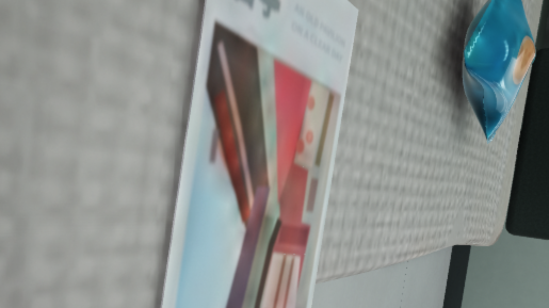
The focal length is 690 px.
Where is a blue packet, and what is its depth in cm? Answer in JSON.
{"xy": [496, 70], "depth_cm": 33.4}
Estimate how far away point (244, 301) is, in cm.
20.5
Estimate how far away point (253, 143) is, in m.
0.193
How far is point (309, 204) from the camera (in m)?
0.232
